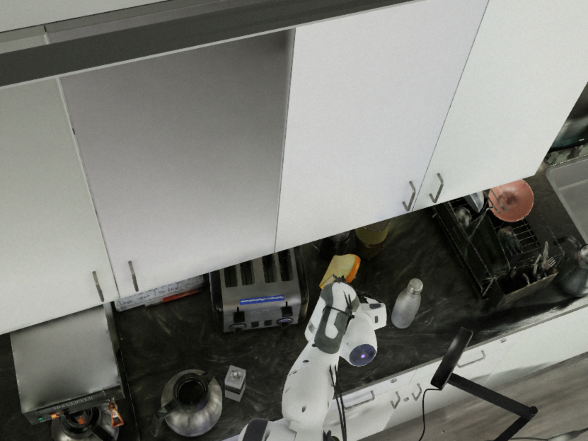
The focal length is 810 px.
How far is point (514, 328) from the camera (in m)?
2.582
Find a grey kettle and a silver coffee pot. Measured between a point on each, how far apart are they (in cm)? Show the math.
Grey kettle: at (580, 284), depth ≈ 262.2 cm
Silver coffee pot: at (199, 405), depth ≈ 217.0 cm
Difference across the image ≈ 116.6 cm
Depth difference = 262.2 - 217.0 = 45.2 cm
Straight-line distance = √(difference across the image² + depth difference²) = √(116.6² + 45.2²) = 125.1 cm
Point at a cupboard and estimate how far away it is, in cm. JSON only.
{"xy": [566, 11], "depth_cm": 170.1}
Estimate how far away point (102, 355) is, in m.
1.920
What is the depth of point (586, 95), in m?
2.326
